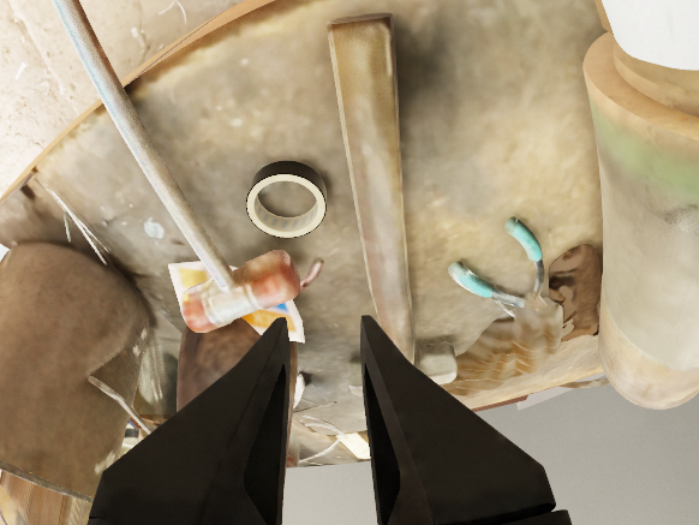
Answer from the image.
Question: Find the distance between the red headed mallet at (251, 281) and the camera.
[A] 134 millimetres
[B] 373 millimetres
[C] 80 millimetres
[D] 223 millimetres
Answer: [D] 223 millimetres

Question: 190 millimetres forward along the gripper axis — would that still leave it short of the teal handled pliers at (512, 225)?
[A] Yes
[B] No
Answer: [B] No

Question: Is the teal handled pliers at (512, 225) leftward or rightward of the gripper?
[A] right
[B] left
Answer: [A] right

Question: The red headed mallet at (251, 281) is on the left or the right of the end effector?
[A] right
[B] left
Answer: [B] left

